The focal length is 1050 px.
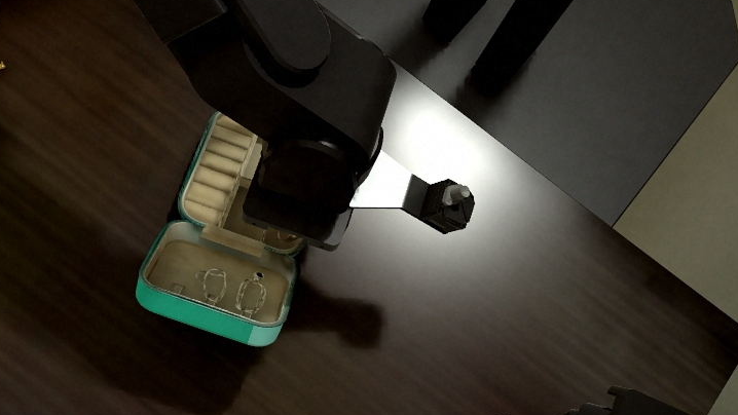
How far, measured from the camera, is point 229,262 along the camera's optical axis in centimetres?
75.0

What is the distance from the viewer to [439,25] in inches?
55.13

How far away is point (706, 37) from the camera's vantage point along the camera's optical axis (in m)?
1.484

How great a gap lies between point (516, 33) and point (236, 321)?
28.86 inches

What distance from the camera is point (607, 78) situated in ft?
4.725

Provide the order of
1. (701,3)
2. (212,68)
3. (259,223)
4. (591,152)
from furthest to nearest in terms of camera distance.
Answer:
(701,3)
(591,152)
(259,223)
(212,68)

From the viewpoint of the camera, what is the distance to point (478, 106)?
139.7 cm

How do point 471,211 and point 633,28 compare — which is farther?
point 633,28

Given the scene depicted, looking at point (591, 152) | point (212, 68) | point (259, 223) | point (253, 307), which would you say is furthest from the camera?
point (591, 152)

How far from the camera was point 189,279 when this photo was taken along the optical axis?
0.713 metres

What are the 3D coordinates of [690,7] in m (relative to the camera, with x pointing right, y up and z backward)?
(0.459, 0.286, -1.493)

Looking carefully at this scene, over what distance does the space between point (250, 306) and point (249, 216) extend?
87 millimetres

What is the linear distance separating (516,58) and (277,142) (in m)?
0.792

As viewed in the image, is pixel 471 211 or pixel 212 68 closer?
pixel 212 68

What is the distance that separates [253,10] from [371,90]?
0.089 m

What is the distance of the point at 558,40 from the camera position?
144.4cm

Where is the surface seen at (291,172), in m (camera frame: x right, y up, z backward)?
(-0.045, 0.020, -0.603)

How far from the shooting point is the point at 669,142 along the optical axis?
142.9cm

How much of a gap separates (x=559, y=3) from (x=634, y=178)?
0.326 metres

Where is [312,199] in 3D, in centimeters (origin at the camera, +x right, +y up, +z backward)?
(-3.4, 0.5, -63.1)

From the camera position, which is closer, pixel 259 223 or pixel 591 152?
pixel 259 223

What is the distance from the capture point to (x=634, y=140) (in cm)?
142.1

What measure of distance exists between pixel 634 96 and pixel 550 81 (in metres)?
0.121
